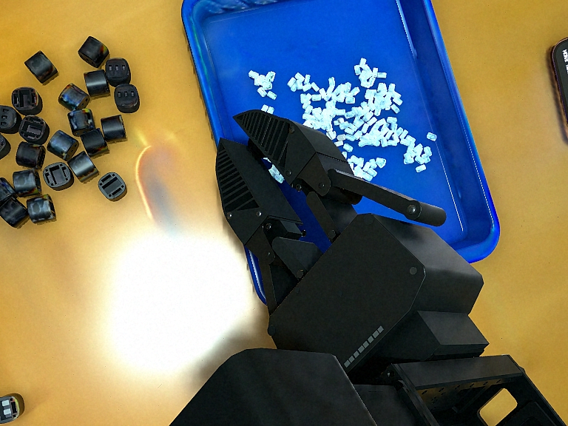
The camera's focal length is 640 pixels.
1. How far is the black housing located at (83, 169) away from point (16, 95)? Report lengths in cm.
6
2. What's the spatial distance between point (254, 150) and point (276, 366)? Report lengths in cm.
21
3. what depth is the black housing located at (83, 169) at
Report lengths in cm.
39
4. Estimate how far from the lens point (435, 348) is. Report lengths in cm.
24
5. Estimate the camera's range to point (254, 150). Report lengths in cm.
37
